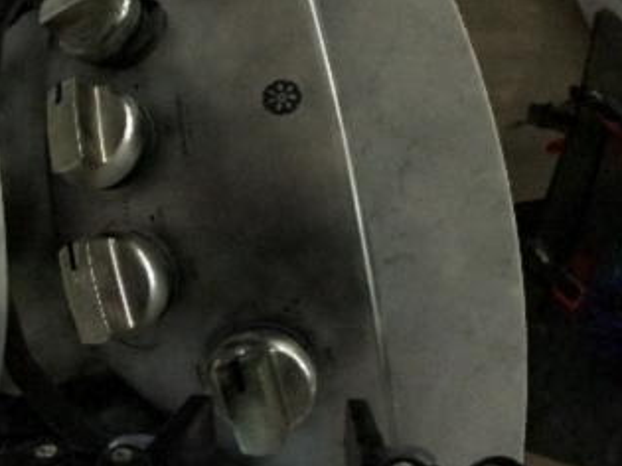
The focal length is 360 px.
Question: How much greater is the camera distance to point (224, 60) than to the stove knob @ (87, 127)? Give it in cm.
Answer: 3.2

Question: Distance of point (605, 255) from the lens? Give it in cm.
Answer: 31.0

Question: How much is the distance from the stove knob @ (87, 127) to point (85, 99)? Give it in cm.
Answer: 1.2

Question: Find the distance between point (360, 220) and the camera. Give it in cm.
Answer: 14.4

